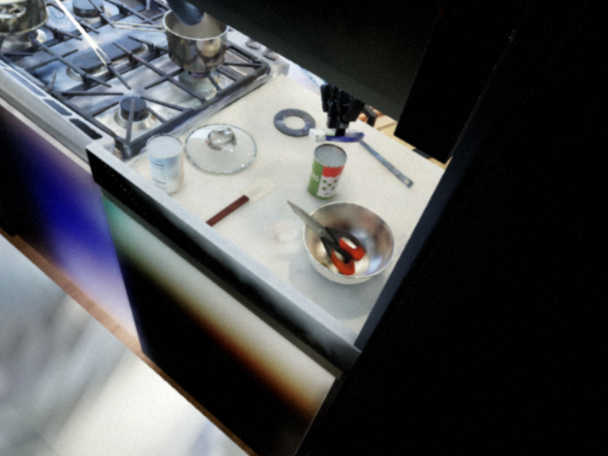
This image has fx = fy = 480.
Input: Guess how far the red handled scissors at pixel x=327, y=241 is from the lens. Tell me briefly.
Output: Depth: 0.99 m.
Input: Guess how far the pot at pixel x=187, y=47 is from the lens. Tell me briefly.
Output: Depth: 1.23 m.
Input: Guess how far the spot at x=103, y=99 is from the lens. Tell me briefly.
Output: Depth: 1.28 m.
Input: Guess how far the spot at x=156, y=154 is from the lens. Tell me briefly.
Output: Depth: 1.00 m.
